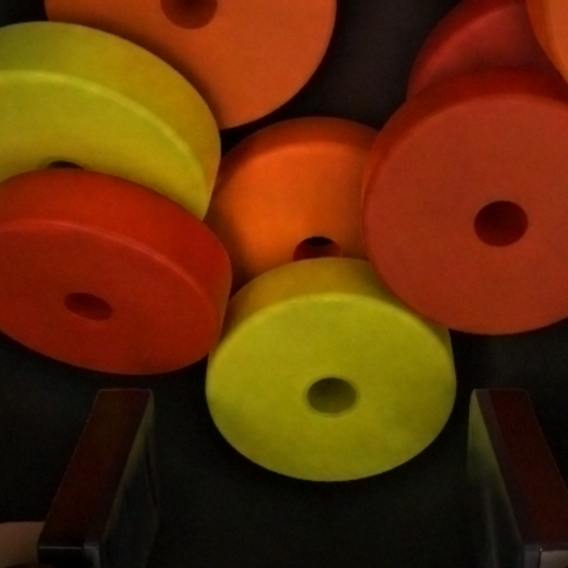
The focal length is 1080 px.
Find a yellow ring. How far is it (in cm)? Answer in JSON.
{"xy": [295, 347], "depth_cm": 15.1}
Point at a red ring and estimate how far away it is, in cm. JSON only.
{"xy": [521, 125], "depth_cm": 13.2}
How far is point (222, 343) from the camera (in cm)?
15.1
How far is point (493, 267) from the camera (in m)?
0.144
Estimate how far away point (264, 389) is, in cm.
15.6
